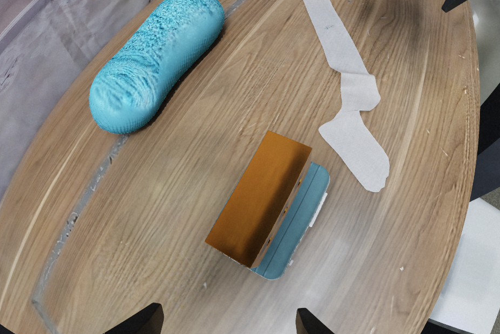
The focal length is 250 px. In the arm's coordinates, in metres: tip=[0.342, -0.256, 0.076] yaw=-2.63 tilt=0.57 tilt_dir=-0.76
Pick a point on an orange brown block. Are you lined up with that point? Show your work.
Orange brown block: pixel (270, 191)
Spot straight below the gripper: (266, 287)
Error right in the picture ≈ 0.015 m
Error up in the picture ≈ 0.079 m
Picture right, in the arm's axes = (cos(yaw), sin(yaw)) = (cos(-2.63), sin(-2.63)) = (-0.872, -0.490)
Picture up, in the arm's axes = (-sin(yaw), cos(yaw)) = (0.490, -0.872)
Move = error right * picture right + error up * picture up = 0.015 * (-0.872, -0.490) + 0.079 * (0.490, -0.872) = (0.026, -0.076) m
Target = tip + move = (0.342, -0.256) + (0.026, -0.076) = (0.368, -0.332) m
Length of the move = sqrt(0.026^2 + (-0.076)^2) = 0.080 m
Lined up (within 0.02 m)? 0.080 >= 0.02, so no
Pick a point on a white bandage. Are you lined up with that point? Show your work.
White bandage: pixel (349, 61)
Spot straight below the gripper: (266, 287)
Error right in the picture ≈ 0.130 m
Error up in the picture ≈ 0.280 m
Picture right, in the arm's axes = (cos(yaw), sin(yaw)) = (cos(-2.63), sin(-2.63)) = (-0.872, -0.490)
Picture up, in the arm's axes = (-sin(yaw), cos(yaw)) = (0.490, -0.872)
Move = error right * picture right + error up * picture up = 0.130 * (-0.872, -0.490) + 0.280 * (0.490, -0.872) = (0.024, -0.308) m
Target = tip + move = (0.342, -0.256) + (0.024, -0.308) = (0.366, -0.564) m
Length of the move = sqrt(0.024^2 + (-0.308)^2) = 0.309 m
Lined up (within 0.02 m)? 0.309 >= 0.02, so no
